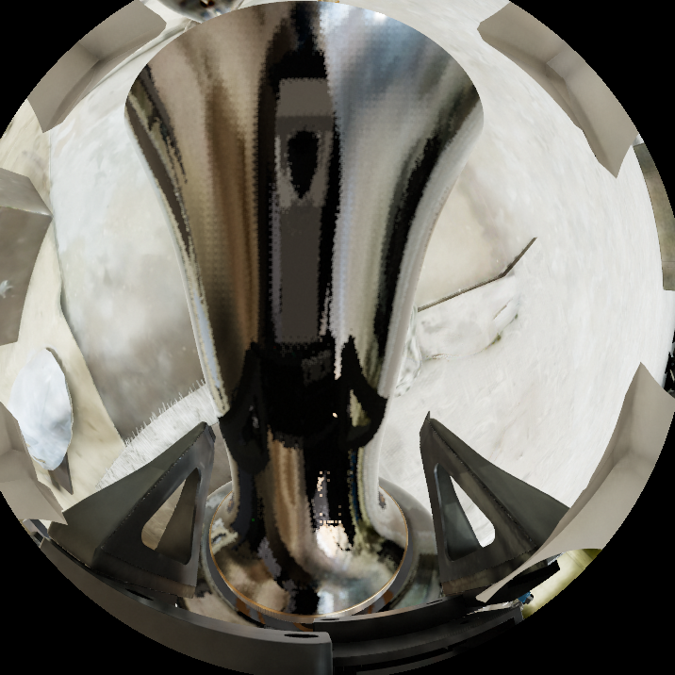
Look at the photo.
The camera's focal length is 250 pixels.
Looking down the gripper's axis, the fingertips are behind the pale bluish-white sheet @ (52,398) by 5.3cm.
The off-center distance of the pale bluish-white sheet @ (52,398) from the gripper centerline is 35.1cm left.
The approach depth from the fingertips to the spot at pixel (459,363) is about 13.2cm.
Compared with the jaws, the spot at pixel (492,364) is off to the right.
The along-axis distance from the fingertips to the spot at pixel (492,364) works out to 13.4cm.
The Euclidean distance from the gripper fingertips to the spot at pixel (522,359) is 31.1cm.
